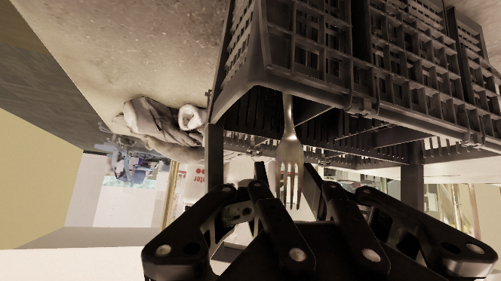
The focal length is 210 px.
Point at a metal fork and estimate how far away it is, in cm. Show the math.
Position in the image: (288, 142)
Opposite edges: (276, 151), (304, 151)
Apparent size = 304 - 276 = 28 px
Physical size ≈ 2.2 cm
Depth = focal length · physical size / apparent size = 210 · 2.2 / 28 = 16.5 cm
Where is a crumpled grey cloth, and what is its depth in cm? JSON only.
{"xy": [167, 123], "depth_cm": 42.0}
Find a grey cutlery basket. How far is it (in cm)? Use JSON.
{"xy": [335, 67], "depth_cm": 11.6}
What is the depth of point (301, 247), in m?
0.072
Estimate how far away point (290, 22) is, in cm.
9.5
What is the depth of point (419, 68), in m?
0.128
